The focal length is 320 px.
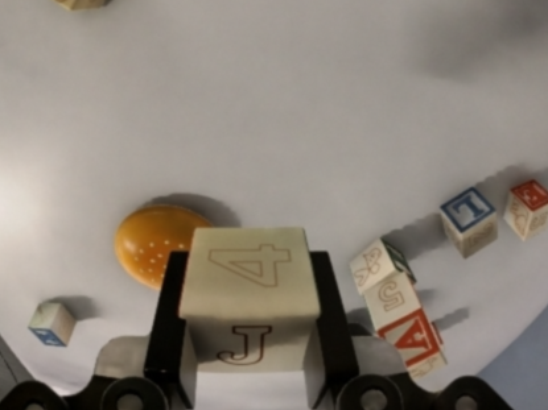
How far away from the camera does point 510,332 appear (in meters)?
0.373

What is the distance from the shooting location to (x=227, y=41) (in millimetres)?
130

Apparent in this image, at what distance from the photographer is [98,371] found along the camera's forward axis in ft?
0.170

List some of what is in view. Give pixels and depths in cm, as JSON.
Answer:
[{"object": "cube", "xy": [52, 317], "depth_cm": 21.4}, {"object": "alphabet block", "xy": [251, 310], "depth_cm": 6.4}]

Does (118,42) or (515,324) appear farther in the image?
(515,324)

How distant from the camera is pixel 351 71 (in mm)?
144

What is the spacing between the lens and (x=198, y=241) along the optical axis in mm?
81

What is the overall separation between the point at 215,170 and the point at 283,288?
0.111m

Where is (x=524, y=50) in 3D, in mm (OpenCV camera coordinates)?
(162, -92, 139)

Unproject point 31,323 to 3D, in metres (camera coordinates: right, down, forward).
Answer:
(-0.210, 0.110, 0.207)

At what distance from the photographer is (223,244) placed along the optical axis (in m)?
0.080

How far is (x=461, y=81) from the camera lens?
5.91 inches

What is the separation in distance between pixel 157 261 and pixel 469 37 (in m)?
0.222

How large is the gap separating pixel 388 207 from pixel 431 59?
95mm

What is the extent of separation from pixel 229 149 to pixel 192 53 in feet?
0.176

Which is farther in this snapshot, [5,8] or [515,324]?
[515,324]

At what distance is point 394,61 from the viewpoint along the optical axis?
14.2 cm
